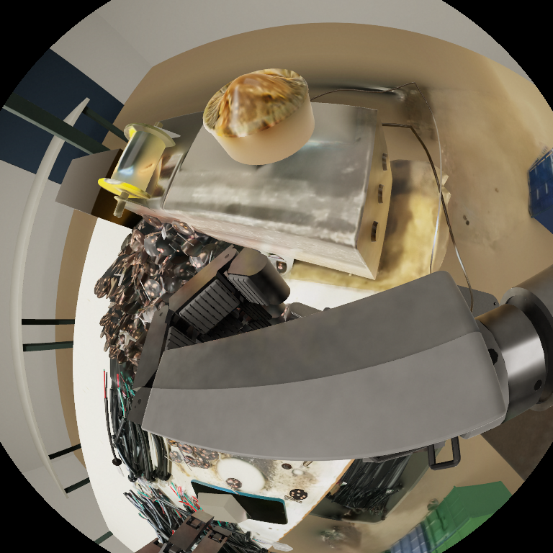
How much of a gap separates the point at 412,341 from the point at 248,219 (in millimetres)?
118

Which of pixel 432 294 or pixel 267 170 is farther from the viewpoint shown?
pixel 267 170

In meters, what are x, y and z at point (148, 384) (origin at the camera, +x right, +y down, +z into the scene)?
(-0.058, 0.049, 0.081)

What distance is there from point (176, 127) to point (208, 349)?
0.22 metres

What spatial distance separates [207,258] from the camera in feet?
0.75

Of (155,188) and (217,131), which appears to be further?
(155,188)

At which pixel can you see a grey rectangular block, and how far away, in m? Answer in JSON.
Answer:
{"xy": [223, 510], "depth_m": 0.192}

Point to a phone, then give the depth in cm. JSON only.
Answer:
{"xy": [259, 507], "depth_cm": 20.2}

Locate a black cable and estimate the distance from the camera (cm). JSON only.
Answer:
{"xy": [118, 461], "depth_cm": 27.3}

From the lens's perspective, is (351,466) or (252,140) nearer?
(252,140)

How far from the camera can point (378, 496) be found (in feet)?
1.75

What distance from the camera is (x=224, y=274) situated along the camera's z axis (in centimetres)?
11.6

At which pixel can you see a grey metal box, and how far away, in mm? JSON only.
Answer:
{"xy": [346, 163], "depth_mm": 121}

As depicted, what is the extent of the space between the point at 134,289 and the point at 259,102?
0.883ft

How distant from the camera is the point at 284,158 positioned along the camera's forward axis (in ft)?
0.43

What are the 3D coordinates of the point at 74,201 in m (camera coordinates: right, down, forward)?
(-0.281, -0.104, 0.206)

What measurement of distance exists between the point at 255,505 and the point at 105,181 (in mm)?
441

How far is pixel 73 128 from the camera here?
0.686 feet

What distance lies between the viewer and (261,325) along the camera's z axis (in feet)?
0.54

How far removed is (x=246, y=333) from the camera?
0.06 meters

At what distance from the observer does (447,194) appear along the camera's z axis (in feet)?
0.64
